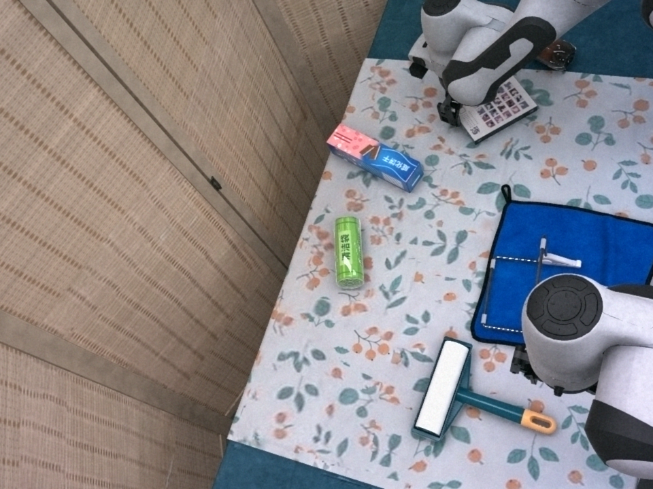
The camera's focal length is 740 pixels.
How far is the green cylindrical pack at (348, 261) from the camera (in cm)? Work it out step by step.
Real span ≈ 14.7 cm
Opposite edges: (346, 216), (350, 288)
Apparent span = √((350 - 346)² + (288 - 216)²) = 72 px
Distance = focal length · real span / apparent span = 740 · 14.7 / 72 = 151.1 cm
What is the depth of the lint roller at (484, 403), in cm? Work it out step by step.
Real span ≈ 22.4 cm
Opposite edges: (427, 383), (555, 428)
Apparent span = √((555 - 427)² + (428 - 383)²) = 136 px
Distance = focal length · real span / apparent span = 740 · 22.4 / 136 = 121.9 cm
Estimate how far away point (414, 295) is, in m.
1.44
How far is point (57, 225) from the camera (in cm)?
131.5
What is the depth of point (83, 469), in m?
1.45
